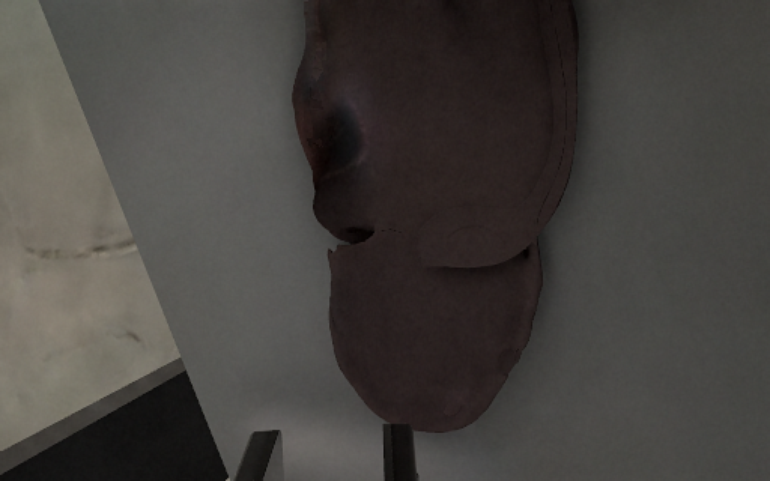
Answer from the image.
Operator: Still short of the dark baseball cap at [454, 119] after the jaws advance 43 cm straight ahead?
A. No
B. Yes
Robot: A
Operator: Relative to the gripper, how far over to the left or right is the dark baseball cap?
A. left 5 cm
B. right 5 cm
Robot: B
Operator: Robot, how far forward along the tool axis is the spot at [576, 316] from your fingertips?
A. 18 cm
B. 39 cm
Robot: A
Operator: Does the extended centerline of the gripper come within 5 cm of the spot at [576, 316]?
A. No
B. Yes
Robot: A
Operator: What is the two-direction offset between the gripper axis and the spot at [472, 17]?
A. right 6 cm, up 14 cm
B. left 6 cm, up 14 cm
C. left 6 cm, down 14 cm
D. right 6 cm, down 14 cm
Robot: A
